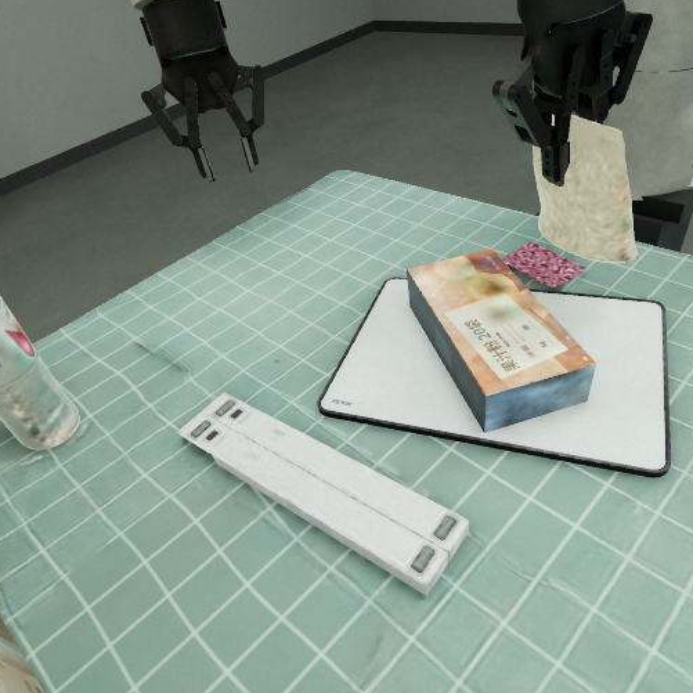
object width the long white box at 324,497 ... 62 mm.
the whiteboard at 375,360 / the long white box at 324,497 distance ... 171 mm.
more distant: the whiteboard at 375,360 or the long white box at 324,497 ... The whiteboard.
